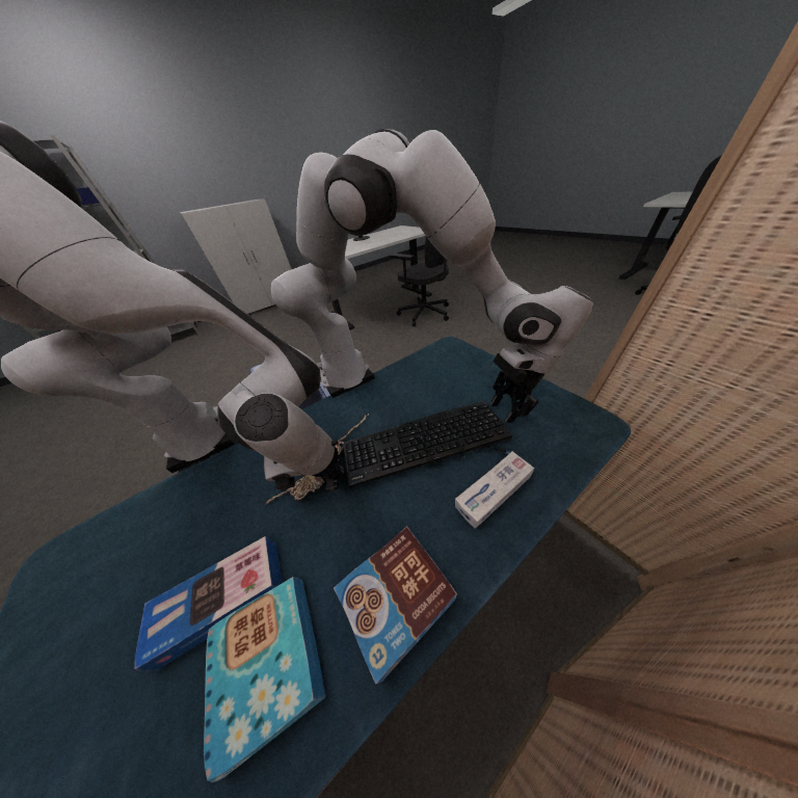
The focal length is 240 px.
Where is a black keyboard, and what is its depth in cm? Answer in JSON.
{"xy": [401, 447], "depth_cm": 66.8}
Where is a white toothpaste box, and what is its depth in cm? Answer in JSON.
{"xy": [478, 505], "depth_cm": 50.9}
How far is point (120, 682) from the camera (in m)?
0.405
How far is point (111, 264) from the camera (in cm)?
27.5
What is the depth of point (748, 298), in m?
0.455
